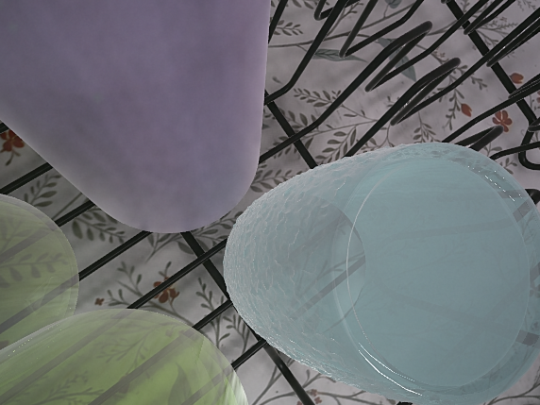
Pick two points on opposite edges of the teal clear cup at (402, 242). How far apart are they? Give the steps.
Actual size ≈ 5.2 cm
Edges: (354, 387), (436, 141)
Size in pixels = √((436 - 354)² + (387 - 141)²) = 259 px
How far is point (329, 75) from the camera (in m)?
0.204
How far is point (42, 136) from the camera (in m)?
0.061
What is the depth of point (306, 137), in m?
0.196
